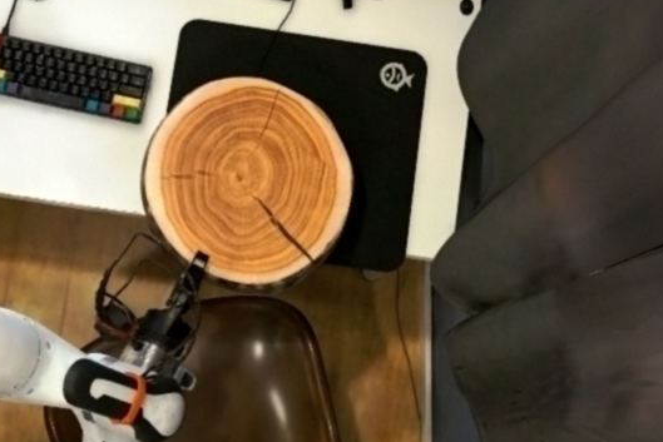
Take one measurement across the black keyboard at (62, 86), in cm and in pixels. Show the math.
Physical size ≈ 10.6 cm
Edge pixels: (58, 107), (71, 48)
Size in the image = √((71 - 58)² + (107 - 48)²) = 60 px
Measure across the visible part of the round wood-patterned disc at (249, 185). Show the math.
Physical size ≈ 34.9 cm
Edge pixels: (157, 126), (338, 242)
Size in the image = √((338 - 157)² + (242 - 126)²) = 215 px
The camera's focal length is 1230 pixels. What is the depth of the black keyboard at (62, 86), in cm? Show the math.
Depth = focal length · physical size / size in the image = 1230 · 10.6 / 60 = 217.3 cm
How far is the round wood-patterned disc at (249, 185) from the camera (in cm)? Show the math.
Depth = focal length · physical size / size in the image = 1230 · 34.9 / 215 = 199.7 cm
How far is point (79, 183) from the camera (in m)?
2.145
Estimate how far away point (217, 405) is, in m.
2.336
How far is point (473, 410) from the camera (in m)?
1.948
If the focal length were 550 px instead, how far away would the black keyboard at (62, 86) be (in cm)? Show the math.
Depth = focal length · physical size / size in the image = 550 · 10.6 / 60 = 97.2 cm
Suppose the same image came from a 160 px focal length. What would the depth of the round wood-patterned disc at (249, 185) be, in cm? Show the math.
Depth = focal length · physical size / size in the image = 160 · 34.9 / 215 = 26.0 cm
